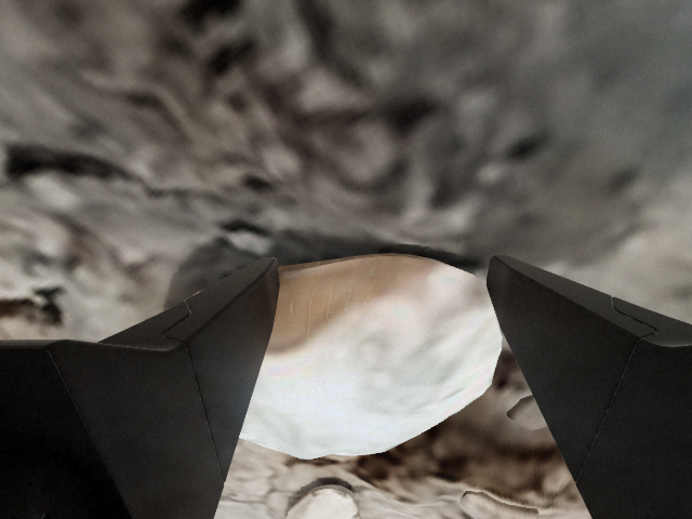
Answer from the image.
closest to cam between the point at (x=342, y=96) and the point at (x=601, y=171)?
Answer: The point at (x=342, y=96) is in front.
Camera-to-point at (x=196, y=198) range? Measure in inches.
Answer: Somewhere near 5.1 in.
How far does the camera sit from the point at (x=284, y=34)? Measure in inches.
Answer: 2.9 in or so.
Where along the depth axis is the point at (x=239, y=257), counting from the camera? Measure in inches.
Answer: The depth is 5.9 in.
